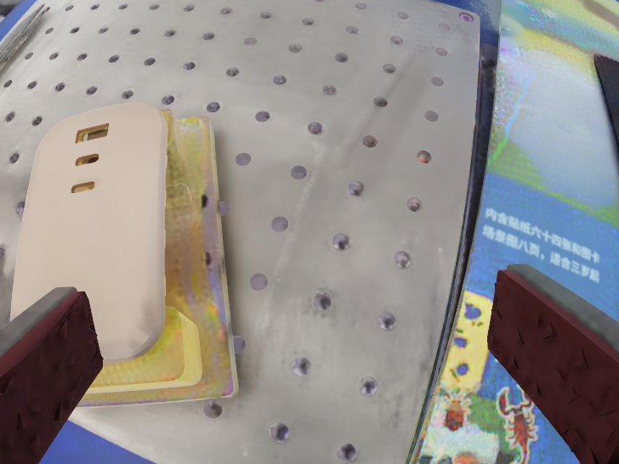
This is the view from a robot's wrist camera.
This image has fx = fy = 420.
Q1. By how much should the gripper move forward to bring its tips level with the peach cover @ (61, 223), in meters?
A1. About 0.048 meters.

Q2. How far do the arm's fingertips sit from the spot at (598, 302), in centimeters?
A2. Distance is 14.3 centimeters.

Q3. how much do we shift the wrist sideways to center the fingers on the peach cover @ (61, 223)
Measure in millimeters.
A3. 71 millimeters to the left to line up with the peach cover @ (61, 223).

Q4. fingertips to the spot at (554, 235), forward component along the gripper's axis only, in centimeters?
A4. 7.8 centimeters from the fingertips.

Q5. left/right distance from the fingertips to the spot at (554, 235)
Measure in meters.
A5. 0.111 meters to the right, roughly.

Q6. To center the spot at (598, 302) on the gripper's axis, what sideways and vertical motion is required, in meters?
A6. The alignment correction needed for the spot at (598, 302) in gripper coordinates is 0.128 meters to the right and 0.023 meters down.

